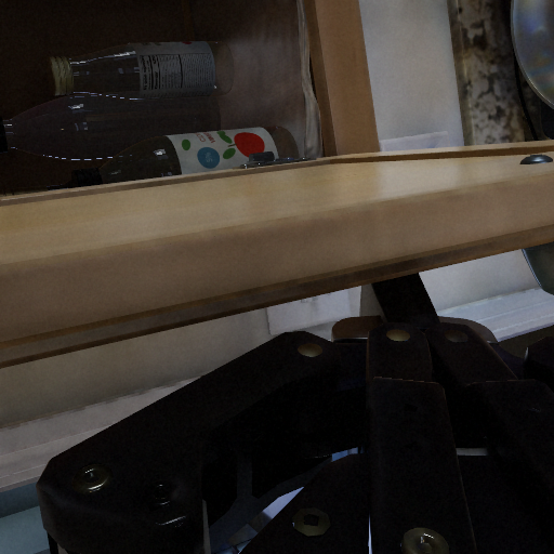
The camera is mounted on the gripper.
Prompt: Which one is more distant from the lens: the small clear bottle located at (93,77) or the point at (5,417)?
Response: point at (5,417)

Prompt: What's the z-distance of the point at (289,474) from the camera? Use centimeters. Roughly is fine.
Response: 12

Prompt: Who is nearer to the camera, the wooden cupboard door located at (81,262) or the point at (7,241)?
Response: wooden cupboard door located at (81,262)

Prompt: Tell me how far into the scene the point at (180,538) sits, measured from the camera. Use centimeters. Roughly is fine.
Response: 8

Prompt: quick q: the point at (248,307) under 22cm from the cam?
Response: Yes.

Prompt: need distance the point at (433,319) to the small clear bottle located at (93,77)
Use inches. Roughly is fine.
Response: 21

